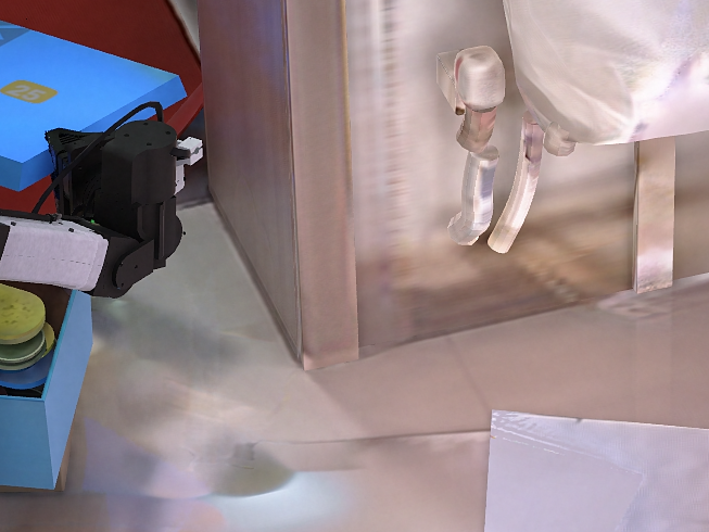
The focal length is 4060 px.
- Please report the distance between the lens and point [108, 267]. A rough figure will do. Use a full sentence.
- The distance between the lens and point [108, 267] is 3.7m.
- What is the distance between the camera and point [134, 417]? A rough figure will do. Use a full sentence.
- From where the picture was taken, point [134, 417] is about 4.0m away.
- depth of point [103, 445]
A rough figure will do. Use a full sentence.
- Point [103, 445] has a depth from the camera of 4.0m.
